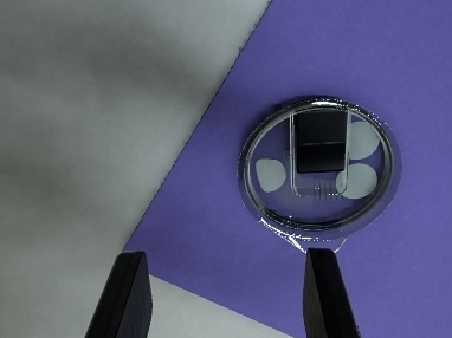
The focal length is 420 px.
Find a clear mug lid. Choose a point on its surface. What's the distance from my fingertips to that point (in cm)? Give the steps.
Where the fingertips would meet: at (227, 275), depth ≈ 10.5 cm
Clear mug lid: at (334, 181), depth ≈ 22.2 cm
Ahead = object depth − fingertip depth = 22.2 − 10.5 = 11.7 cm
Right of the fingertips ≈ 5.3 cm
Down from the fingertips ≈ -1.5 cm
Distance = √(ahead² + right² + down²) = √(11.7² + 5.3² + (-1.5)²) = 12.9 cm
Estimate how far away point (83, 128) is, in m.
0.22
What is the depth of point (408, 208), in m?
0.23
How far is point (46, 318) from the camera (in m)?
0.28
